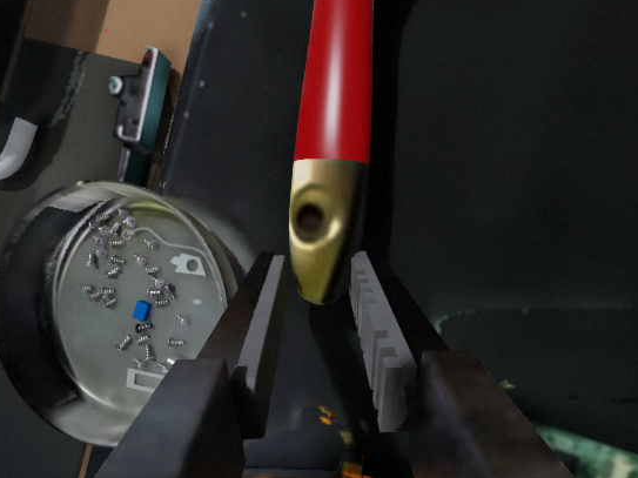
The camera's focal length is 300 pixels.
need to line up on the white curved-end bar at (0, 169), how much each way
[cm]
Move the gripper 12.1 cm to the left and 2.1 cm up.
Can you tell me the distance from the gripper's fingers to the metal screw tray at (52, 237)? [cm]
11.1 cm.
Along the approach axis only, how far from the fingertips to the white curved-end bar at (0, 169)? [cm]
5.2 cm.
